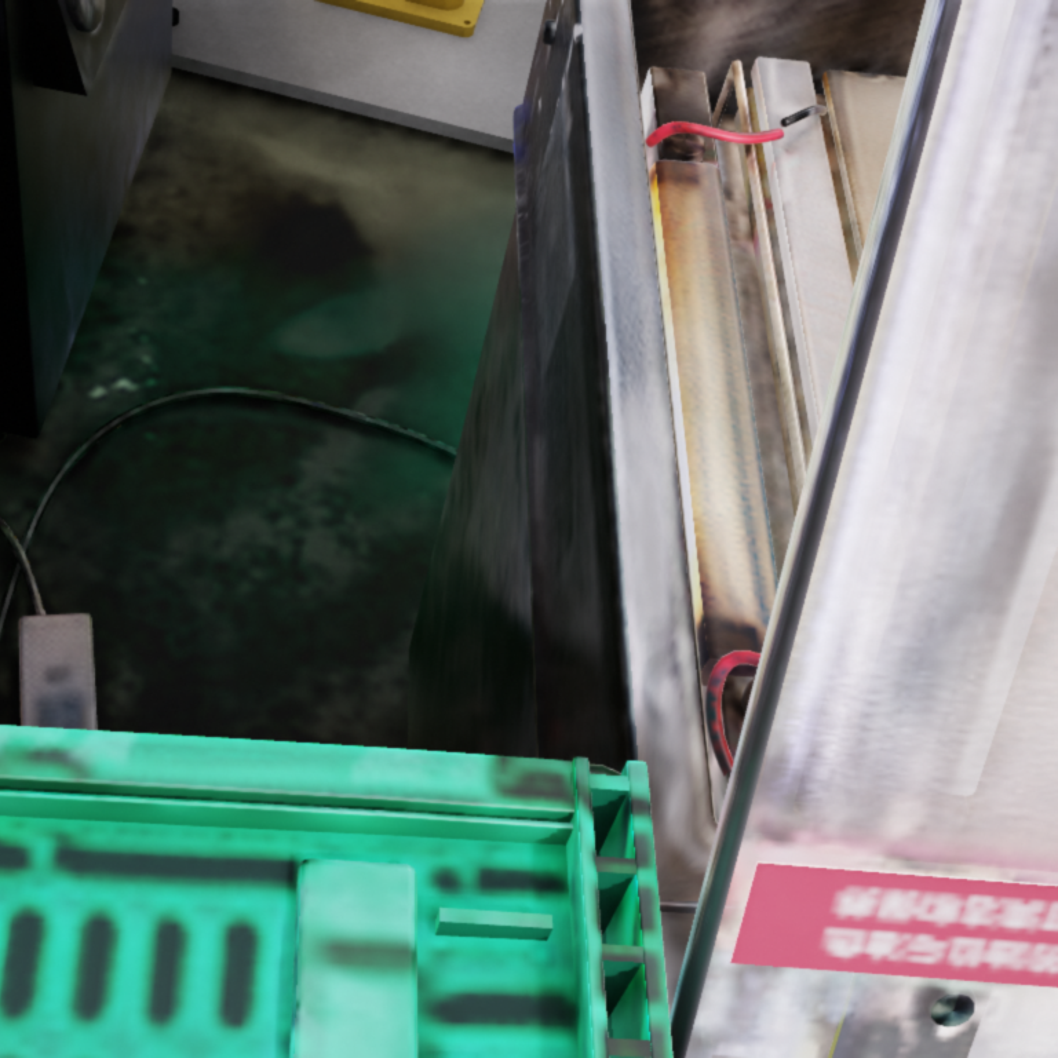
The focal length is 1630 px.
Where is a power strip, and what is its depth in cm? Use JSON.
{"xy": [51, 699], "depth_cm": 110.0}
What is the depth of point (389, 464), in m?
1.293
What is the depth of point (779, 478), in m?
0.595
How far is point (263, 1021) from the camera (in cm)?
33.5
